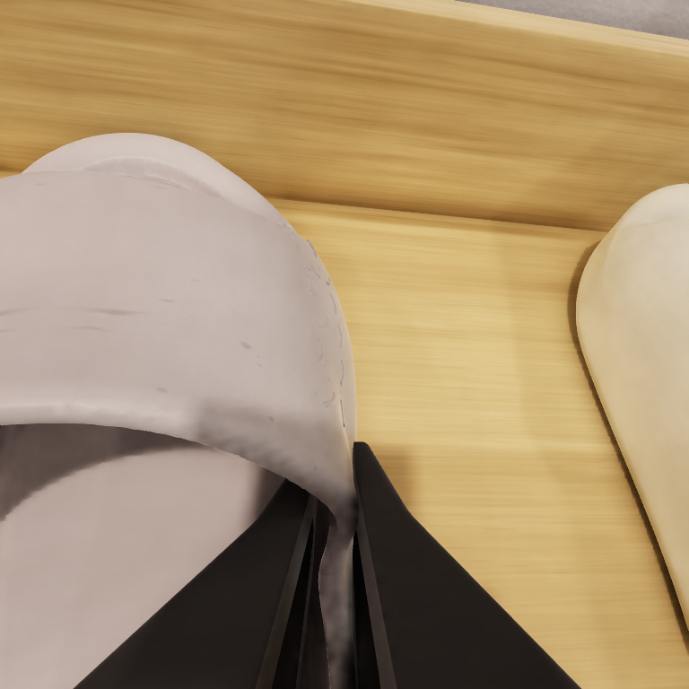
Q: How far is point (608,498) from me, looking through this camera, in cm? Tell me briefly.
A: It's roughly 16.0 cm from the lens.
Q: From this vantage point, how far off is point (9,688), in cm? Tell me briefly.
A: It's about 9.3 cm away.
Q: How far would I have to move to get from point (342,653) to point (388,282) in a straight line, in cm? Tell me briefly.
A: roughly 13.6 cm
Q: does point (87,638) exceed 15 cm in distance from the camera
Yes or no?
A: no
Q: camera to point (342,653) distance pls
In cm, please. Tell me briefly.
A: I'd estimate 8.7 cm.
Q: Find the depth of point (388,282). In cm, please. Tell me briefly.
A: Looks like 19.5 cm.
